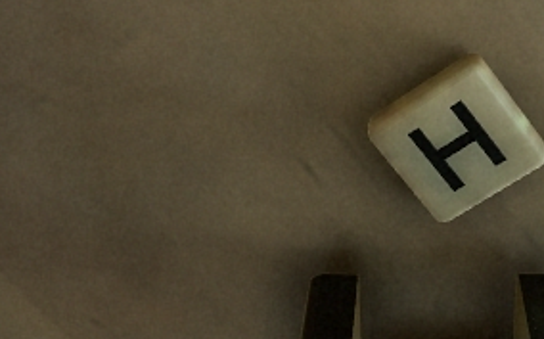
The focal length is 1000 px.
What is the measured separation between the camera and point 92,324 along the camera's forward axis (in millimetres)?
165

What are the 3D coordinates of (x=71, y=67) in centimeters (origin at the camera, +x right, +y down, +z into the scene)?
(-2.8, -1.4, 14.3)

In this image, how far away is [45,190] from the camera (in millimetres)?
154

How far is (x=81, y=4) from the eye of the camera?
13.8 cm

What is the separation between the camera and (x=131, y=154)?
14.9cm

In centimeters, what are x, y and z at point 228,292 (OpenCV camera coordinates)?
(-0.6, 1.9, 15.9)

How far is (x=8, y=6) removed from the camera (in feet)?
0.458

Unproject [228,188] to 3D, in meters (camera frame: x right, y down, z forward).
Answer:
(-0.006, 0.003, 0.150)

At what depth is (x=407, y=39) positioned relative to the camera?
13.5cm

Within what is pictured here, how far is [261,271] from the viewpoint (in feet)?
0.512

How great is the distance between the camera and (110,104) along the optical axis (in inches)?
5.72

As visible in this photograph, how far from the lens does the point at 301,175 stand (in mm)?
147
